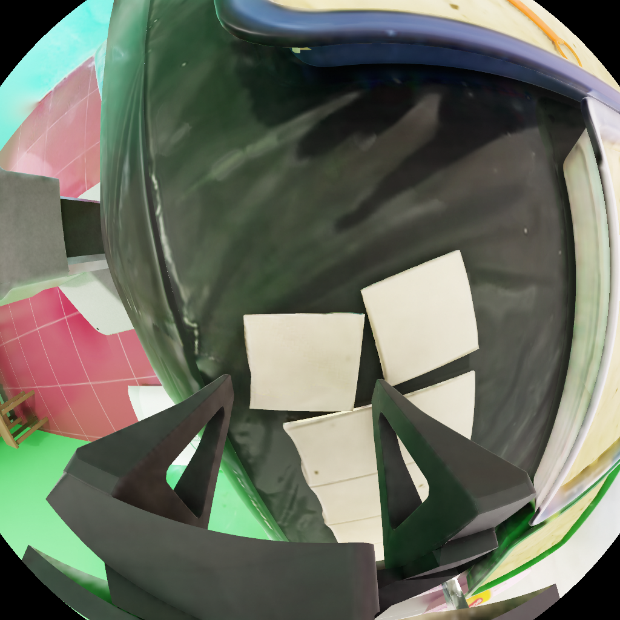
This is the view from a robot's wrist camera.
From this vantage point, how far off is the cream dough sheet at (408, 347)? Approx. 4.5 inches
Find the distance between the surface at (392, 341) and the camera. Approx. 4.5 inches
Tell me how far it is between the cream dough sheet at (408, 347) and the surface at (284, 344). Approx. 2.2 inches
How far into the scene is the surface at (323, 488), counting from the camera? Approx. 5.4 inches
